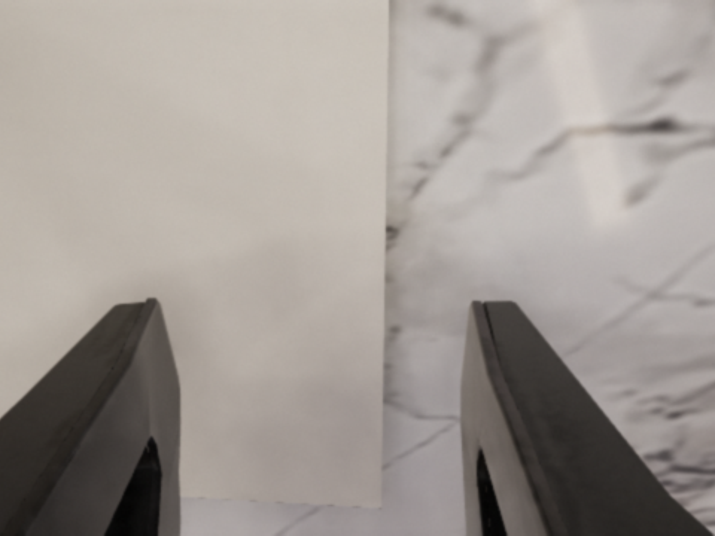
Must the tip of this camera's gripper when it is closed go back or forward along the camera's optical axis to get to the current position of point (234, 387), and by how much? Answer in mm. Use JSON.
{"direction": "forward", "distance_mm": 44}

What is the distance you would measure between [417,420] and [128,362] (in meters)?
0.074

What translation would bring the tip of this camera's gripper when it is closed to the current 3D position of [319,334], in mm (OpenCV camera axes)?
(-4, 1, 34)

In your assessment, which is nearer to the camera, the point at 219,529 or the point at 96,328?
the point at 96,328

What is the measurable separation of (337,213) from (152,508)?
4.5 centimetres

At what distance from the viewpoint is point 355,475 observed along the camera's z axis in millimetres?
147

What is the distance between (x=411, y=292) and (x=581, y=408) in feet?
0.186

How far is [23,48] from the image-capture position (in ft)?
0.320

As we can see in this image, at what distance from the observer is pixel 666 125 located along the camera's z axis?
0.099m

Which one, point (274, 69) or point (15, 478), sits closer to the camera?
point (15, 478)

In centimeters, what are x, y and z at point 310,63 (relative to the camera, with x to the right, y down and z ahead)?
(-0.5, -2.4, 9.6)

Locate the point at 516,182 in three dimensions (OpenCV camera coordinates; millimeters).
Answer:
(20, -11, 106)

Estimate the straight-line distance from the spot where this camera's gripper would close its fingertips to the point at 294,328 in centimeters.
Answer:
3.5

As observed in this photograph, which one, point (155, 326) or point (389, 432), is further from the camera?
point (389, 432)

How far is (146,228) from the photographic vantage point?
0.114 meters

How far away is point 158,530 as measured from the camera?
8.2cm

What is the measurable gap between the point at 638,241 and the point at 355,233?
0.125 ft

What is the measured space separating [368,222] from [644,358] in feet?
0.160

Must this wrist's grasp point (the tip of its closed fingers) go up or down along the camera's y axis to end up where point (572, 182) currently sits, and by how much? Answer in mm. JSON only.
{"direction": "up", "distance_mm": 20}

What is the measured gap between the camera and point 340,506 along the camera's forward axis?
6.19 inches

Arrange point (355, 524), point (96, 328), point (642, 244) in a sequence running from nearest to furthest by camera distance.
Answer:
point (96, 328) → point (642, 244) → point (355, 524)

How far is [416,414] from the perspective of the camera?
0.138 m

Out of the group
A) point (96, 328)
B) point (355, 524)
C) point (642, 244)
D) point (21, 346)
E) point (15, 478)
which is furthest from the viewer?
point (355, 524)

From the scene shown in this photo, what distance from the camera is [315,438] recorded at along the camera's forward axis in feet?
0.463

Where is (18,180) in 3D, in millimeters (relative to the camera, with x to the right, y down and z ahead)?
(-45, -11, 110)

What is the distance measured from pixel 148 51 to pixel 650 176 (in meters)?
0.063

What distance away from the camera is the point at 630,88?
9.7 cm
